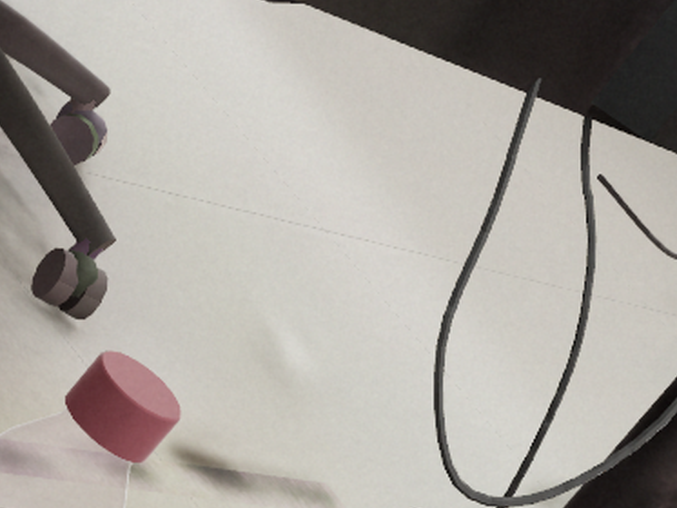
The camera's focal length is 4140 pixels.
the cable @ 663,420 camera range - 1.86 metres
greater camera distance (the spot at 120,409, the spot at 501,501) - the spot at 501,501
distance the spot at 501,501 to the spot at 661,420 - 0.08 metres
